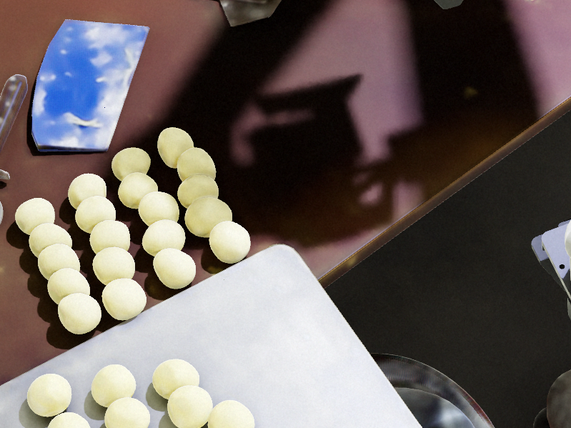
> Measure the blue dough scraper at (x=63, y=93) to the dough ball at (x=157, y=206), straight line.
About 0.16 meters.
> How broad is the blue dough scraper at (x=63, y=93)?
About 0.08 meters.
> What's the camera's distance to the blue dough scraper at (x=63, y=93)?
About 2.23 meters.
